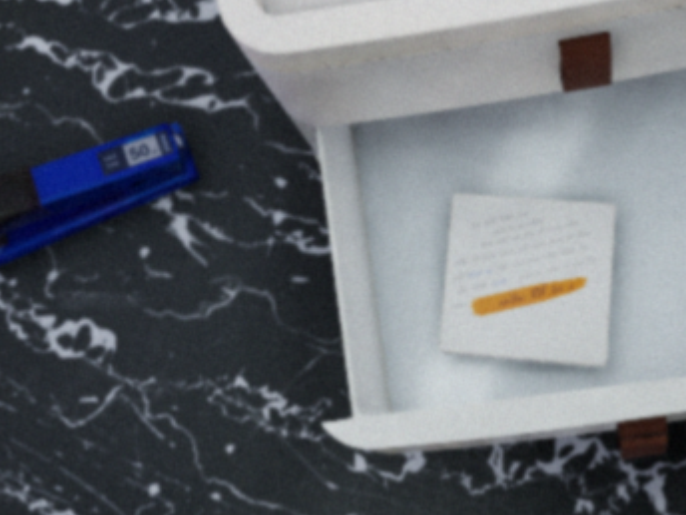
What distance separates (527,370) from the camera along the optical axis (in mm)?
579

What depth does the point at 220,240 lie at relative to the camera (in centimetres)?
70.7

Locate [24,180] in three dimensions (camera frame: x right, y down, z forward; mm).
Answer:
(-180, -43, 677)

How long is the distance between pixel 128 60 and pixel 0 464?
0.826ft

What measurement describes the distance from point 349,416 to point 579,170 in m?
0.192

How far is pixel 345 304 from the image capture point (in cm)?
53.5

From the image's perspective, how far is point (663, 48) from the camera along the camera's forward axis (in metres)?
0.495

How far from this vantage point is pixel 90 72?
29.16 inches

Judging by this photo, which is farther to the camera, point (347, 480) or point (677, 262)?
point (347, 480)

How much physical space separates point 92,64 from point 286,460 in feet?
0.888

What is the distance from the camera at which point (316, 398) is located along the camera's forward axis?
0.680 metres

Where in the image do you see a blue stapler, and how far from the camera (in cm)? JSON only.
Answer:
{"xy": [68, 206], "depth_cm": 69.6}

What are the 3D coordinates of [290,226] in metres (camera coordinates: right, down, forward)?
(-0.031, -0.018, 0.701)

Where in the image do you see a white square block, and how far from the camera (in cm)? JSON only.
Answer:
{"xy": [527, 256], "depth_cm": 57.5}

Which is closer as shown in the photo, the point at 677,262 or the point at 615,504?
the point at 677,262

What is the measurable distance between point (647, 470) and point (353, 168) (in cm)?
22.4

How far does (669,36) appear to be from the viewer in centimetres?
48.2

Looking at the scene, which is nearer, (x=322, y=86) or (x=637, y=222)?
(x=322, y=86)

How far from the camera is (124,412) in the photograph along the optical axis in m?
0.698
